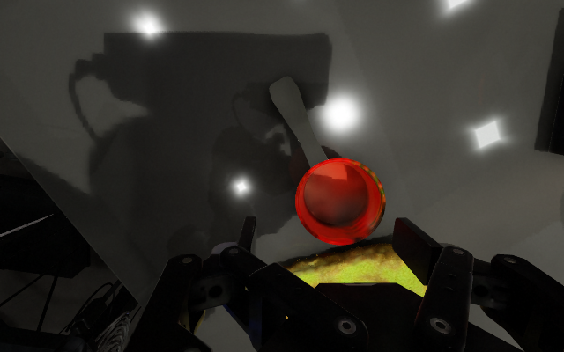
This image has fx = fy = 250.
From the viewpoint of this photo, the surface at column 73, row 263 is 1050 millimetres away.
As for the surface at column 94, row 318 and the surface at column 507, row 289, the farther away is the surface at column 94, row 318.
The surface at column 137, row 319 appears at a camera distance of 1383 millimetres.
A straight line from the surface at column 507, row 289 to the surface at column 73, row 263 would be 1385 millimetres long.
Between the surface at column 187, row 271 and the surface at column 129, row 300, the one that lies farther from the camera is the surface at column 129, row 300.
